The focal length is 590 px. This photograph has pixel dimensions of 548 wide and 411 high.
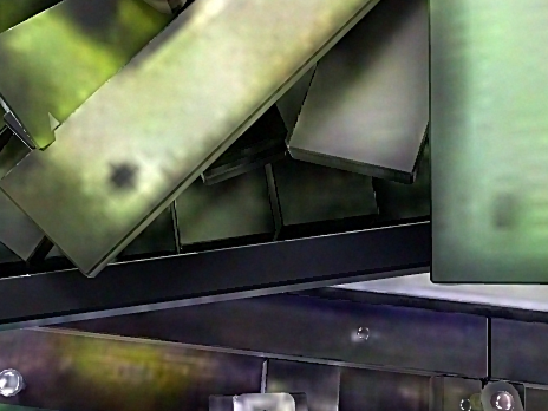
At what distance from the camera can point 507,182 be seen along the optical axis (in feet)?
0.327

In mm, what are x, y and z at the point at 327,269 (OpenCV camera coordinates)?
(10, 12, 114)

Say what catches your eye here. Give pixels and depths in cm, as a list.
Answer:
- long green bar [246, 71]: 10.6 cm

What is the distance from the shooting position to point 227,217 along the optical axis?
14.8 cm

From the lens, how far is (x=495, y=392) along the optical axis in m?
0.179

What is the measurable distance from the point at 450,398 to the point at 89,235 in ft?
0.471

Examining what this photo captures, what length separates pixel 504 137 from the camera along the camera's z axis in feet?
0.332

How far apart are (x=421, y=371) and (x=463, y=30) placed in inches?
4.82

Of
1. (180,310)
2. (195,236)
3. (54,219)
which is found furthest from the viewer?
(180,310)

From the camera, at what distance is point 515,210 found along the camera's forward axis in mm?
98

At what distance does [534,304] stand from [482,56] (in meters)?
0.127

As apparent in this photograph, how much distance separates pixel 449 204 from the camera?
0.333 ft

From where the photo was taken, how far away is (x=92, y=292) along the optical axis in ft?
0.352

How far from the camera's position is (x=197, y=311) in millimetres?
190

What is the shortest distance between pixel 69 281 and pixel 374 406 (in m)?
0.131

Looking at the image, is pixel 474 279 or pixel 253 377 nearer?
pixel 474 279

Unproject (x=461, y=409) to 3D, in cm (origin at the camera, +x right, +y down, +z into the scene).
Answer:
(6.0, 6.6, 19.2)

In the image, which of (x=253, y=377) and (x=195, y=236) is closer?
(x=195, y=236)
